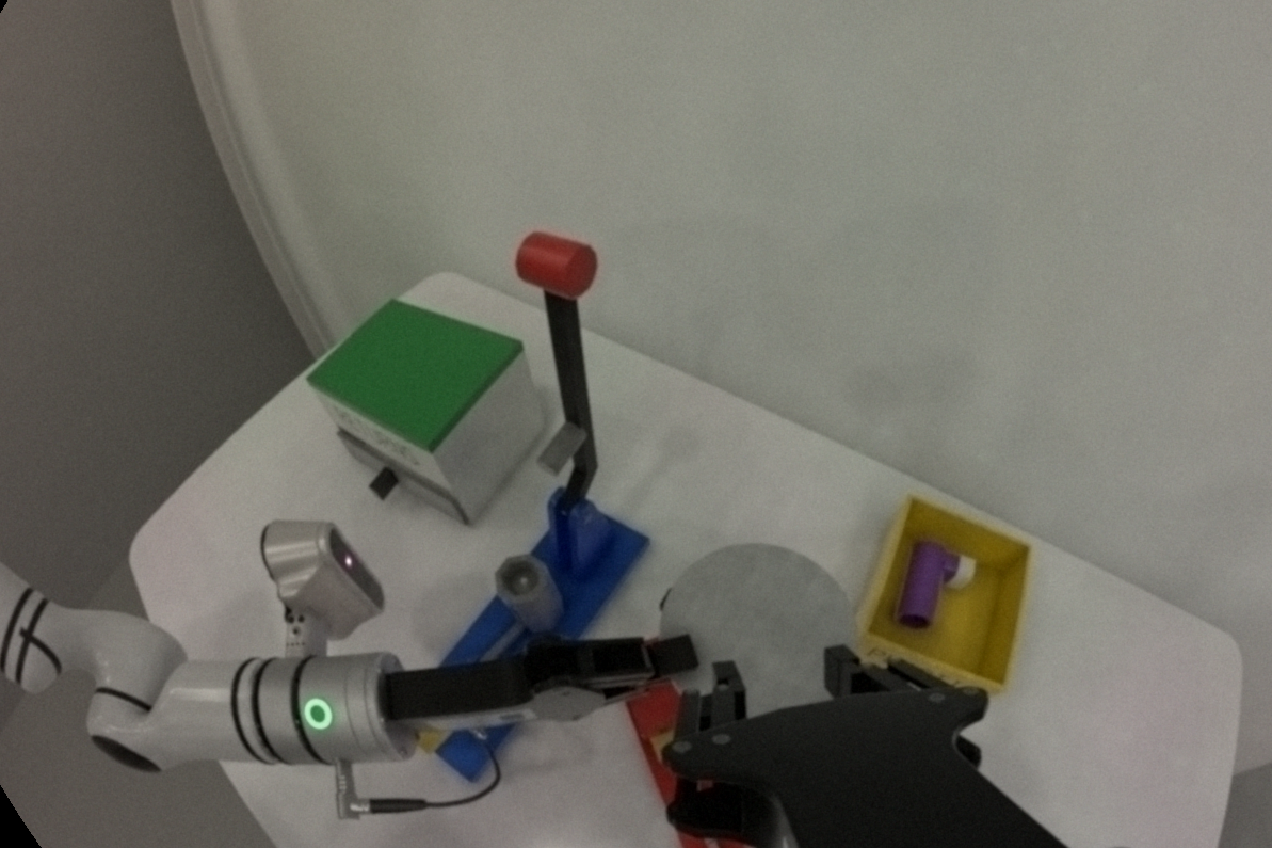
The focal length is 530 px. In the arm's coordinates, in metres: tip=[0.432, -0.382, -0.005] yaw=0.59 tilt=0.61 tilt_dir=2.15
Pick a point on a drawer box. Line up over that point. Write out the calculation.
Drawer box: at (415, 413)
Going straight down, the gripper lands at: (758, 699)
Gap right in the image ≈ -0.222 m
Gap up in the image ≈ 0.213 m
Image right, in the arm's axes = (cos(yaw), sin(yaw)) = (cos(0.59), sin(0.59)) = (0.831, 0.556)
Image up, in the arm's axes = (-sin(yaw), cos(yaw)) = (-0.556, 0.831)
Move = gap right × image right + gap up × image up = -0.222 × (0.831, 0.556) + 0.213 × (-0.556, 0.831) = (-0.303, 0.054) m
New position = tip + move = (0.432, -0.382) + (-0.303, 0.054) = (0.129, -0.328) m
Distance to move = √((-0.303)² + 0.054²) = 0.308 m
Lined up already (within 0.02 m)? 0.308 ≥ 0.02, so no
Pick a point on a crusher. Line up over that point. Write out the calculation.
Crusher: at (579, 549)
Going straight down, the gripper lands at: (758, 699)
Gap right in the image ≈ -0.100 m
Gap up in the image ≈ 0.128 m
Image right, in the arm's axes = (cos(yaw), sin(yaw)) = (cos(0.59), sin(0.59)) = (0.831, 0.556)
Image up, in the arm's axes = (-sin(yaw), cos(yaw)) = (-0.556, 0.831)
Move = gap right × image right + gap up × image up = -0.100 × (0.831, 0.556) + 0.128 × (-0.556, 0.831) = (-0.154, 0.051) m
New position = tip + move = (0.432, -0.382) + (-0.154, 0.051) = (0.278, -0.331) m
Distance to move = √((-0.154)² + 0.051²) = 0.162 m
Lined up already (within 0.02 m)? 0.162 ≥ 0.02, so no
